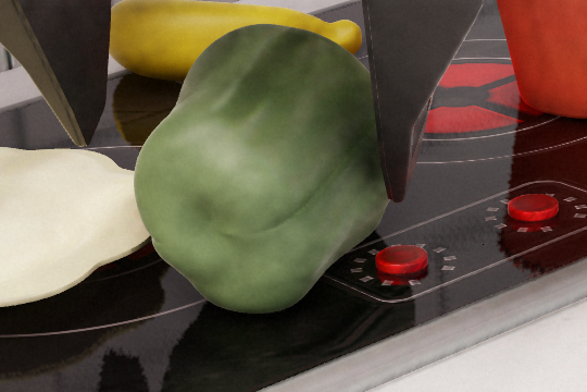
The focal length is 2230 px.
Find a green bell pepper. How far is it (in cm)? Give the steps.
Location: (211, 191)
Edges: (181, 87), (354, 246)
Size in the image = √((354 − 181)² + (246 − 87)²) = 235 px
Real size ≈ 4.8 cm
Distance from the camera = focal length × real size ÷ size in the image = 2230 × 4.8 ÷ 235 = 45.5 cm
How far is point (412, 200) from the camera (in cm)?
49.2
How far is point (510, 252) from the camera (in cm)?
46.0
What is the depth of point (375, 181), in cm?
45.7
